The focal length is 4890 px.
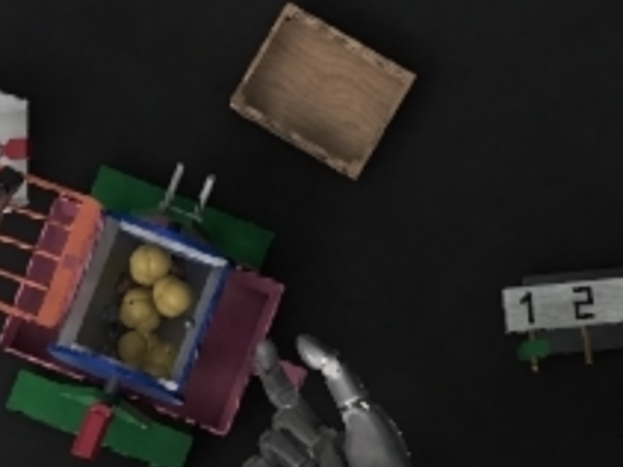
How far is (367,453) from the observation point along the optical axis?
11.333ft

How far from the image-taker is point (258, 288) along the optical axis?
145.70 inches

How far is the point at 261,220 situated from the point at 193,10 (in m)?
0.169

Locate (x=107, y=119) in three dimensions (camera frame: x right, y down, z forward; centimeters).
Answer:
(-15.5, -8.7, 372.4)

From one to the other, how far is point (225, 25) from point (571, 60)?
26.6 cm

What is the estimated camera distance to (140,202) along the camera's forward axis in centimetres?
369.1

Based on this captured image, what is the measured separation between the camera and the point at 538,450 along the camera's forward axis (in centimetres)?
371.5

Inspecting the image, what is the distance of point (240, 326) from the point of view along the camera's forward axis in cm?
370.6

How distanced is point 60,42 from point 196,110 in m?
0.116

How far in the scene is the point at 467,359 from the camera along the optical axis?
372.0cm

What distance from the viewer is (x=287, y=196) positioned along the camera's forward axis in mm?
3725

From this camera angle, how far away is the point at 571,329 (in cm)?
371.6

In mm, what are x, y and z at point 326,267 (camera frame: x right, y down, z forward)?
(11, 26, 3721)

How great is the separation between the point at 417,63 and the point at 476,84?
0.048 m
